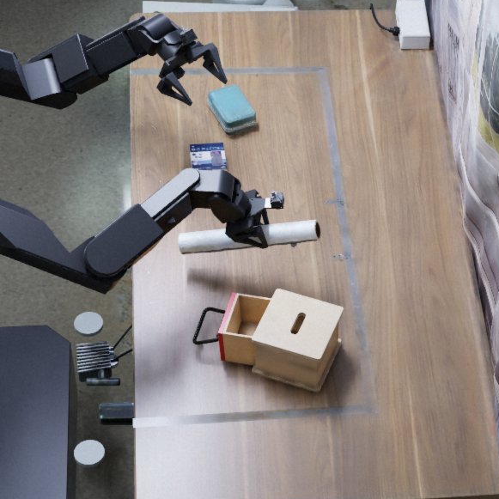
Query: How about the small teal case near column 241, row 118, does it exceed 0.06 m across? Yes or no?
Result: yes
Query: The wooden box near column 285, row 351 is how far from the camera?
Result: 3.50 m or so.
Query: Which is farther out, the white power outlet box near column 416, row 9 or the red fronted wooden drawer near column 239, row 340?
Result: It's the white power outlet box.
Query: Need depth of the small teal case near column 241, row 118 from the camera.
Result: It's about 4.01 m away.
